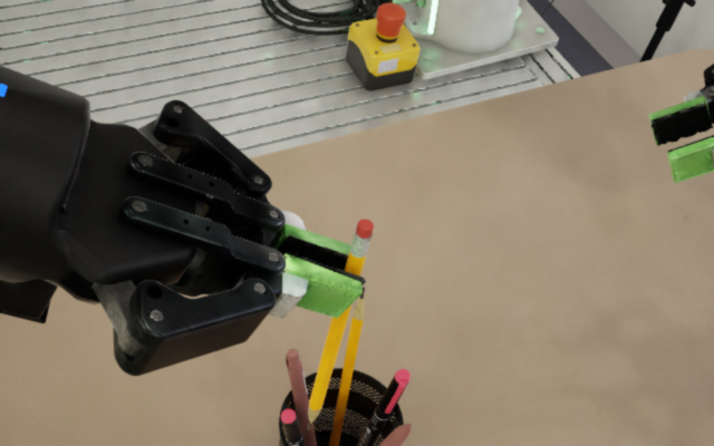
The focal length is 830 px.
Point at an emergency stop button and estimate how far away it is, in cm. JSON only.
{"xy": [394, 62], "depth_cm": 109.2}
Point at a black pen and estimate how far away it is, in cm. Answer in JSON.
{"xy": [373, 425], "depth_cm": 56.9}
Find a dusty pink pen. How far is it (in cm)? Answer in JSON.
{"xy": [392, 439], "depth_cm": 51.3}
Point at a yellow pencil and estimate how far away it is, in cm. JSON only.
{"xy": [327, 355], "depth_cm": 39.9}
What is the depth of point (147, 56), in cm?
111.1
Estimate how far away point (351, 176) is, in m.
0.827
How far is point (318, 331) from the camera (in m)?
0.705
